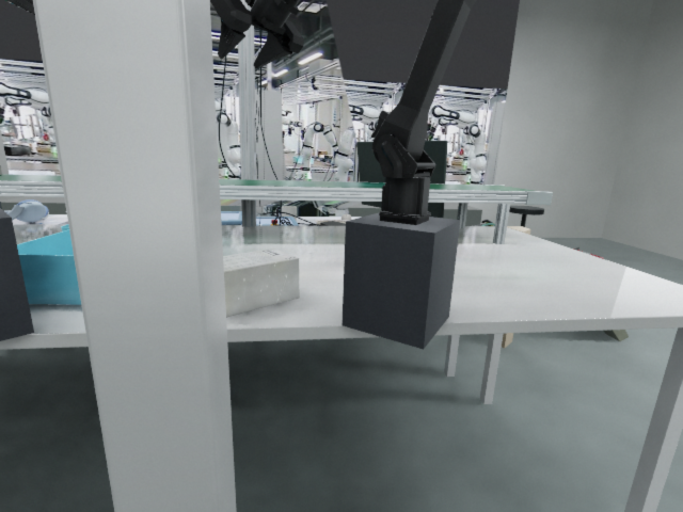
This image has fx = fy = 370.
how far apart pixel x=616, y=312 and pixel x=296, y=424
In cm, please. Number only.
120
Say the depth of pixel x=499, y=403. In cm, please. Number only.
166
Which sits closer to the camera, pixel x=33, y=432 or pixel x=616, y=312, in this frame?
pixel x=616, y=312
